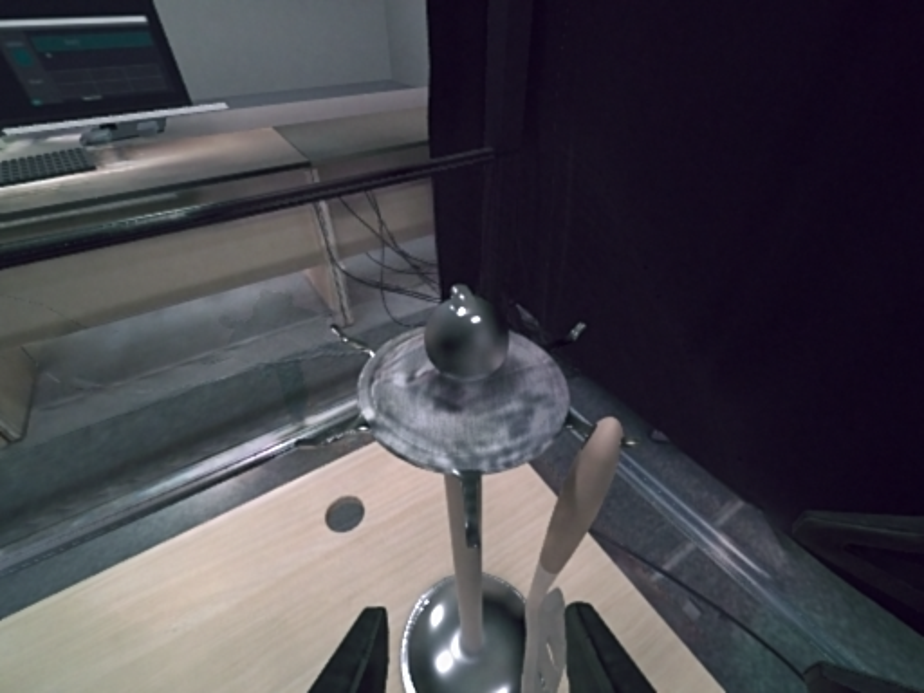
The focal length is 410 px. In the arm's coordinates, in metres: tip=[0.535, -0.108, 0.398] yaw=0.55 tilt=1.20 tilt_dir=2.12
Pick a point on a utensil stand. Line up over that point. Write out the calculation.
Utensil stand: at (506, 406)
Going straight down, the gripper lands: below the image
Gap right in the image ≈ 0.013 m
Gap up in the image ≈ 0.073 m
Image right, in the arm's axes = (cos(yaw), sin(yaw)) = (cos(0.55), sin(0.55)) = (0.853, 0.523)
Image up, in the arm's axes = (-sin(yaw), cos(yaw)) = (-0.523, 0.853)
Move = gap right × image right + gap up × image up = 0.013 × (0.853, 0.523) + 0.073 × (-0.523, 0.853) = (-0.027, 0.069) m
Goal = tip + move = (0.535, -0.108) + (-0.027, 0.069) = (0.508, -0.039) m
Length of the move = √((-0.027)² + 0.069²) = 0.074 m
Already lined up (within 0.02 m)? 0.074 ≥ 0.02, so no
